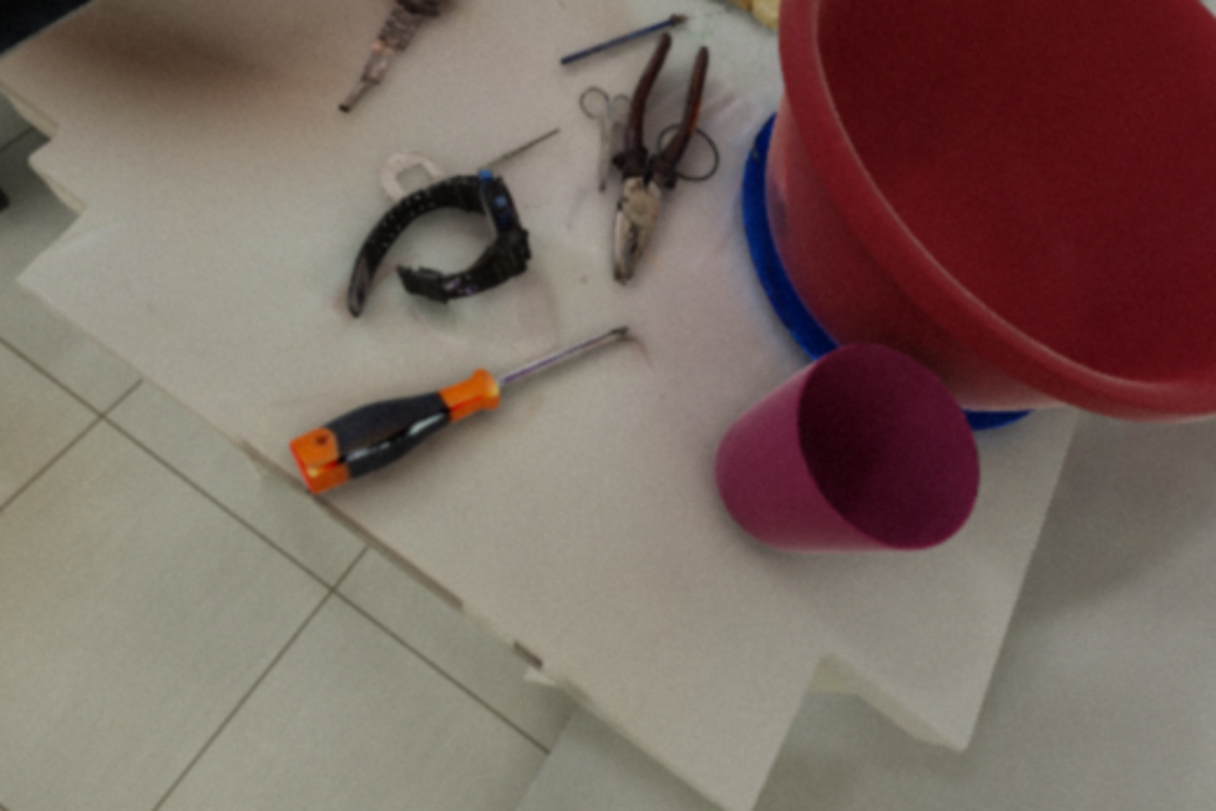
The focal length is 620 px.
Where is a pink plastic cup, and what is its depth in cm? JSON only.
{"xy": [852, 454], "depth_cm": 37.4}
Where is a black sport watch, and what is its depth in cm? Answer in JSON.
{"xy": [494, 204], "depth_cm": 33.1}
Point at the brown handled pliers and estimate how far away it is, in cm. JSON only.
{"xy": [662, 171], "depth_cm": 40.7}
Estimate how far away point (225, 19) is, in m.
0.382
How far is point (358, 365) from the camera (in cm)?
34.1
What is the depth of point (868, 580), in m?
0.377
